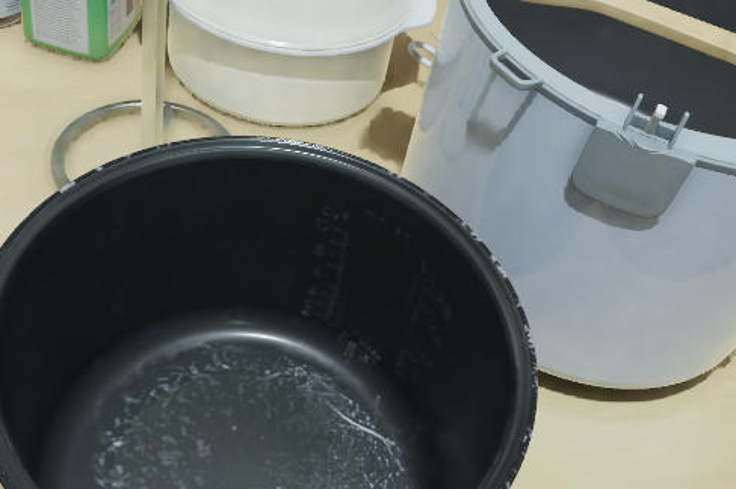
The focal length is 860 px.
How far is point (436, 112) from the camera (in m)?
0.51
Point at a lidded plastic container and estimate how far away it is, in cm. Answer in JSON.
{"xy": [257, 80], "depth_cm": 65.1}
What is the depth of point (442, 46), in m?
0.51
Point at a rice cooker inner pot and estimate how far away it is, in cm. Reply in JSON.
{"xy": [357, 372], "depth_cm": 51.7}
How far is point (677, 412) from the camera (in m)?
0.55
